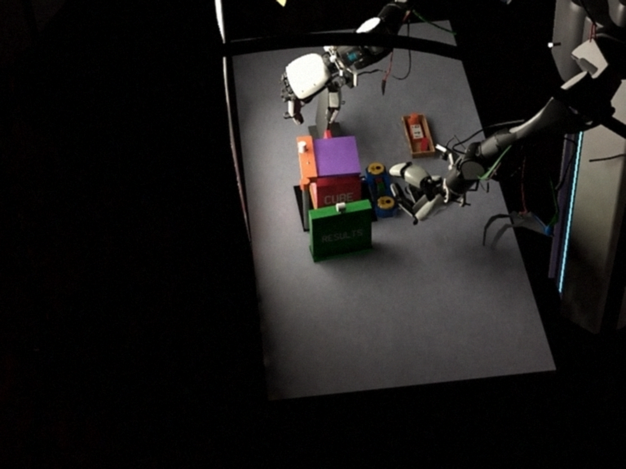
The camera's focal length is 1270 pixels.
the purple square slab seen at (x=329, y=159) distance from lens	2.85m
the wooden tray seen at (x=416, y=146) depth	3.08m
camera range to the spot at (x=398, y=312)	2.72m
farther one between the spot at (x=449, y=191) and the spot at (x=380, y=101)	the spot at (x=380, y=101)
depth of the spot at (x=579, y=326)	3.35m
